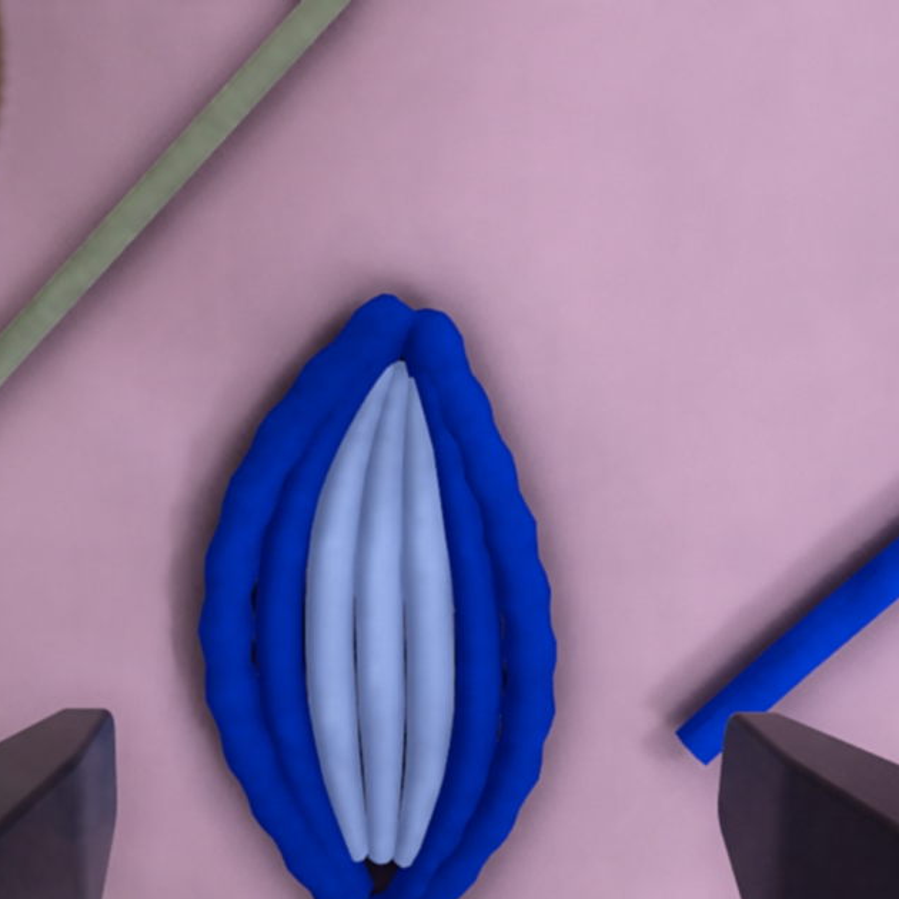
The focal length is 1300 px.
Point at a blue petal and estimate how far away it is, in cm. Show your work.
Location: (415, 435)
Opposite edges: (198, 626), (550, 588)
Size in pixels = sqrt((550 - 198)^2 + (626 - 588)^2) = 354 px
Real size ≈ 3.8 cm
Depth = focal length * real size / size in pixels = 1300 * 3.8 / 354 = 14.0 cm
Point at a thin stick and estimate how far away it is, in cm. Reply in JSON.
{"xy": [209, 133], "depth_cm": 13.1}
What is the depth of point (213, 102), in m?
0.131
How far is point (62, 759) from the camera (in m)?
0.093
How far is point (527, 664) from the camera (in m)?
0.143
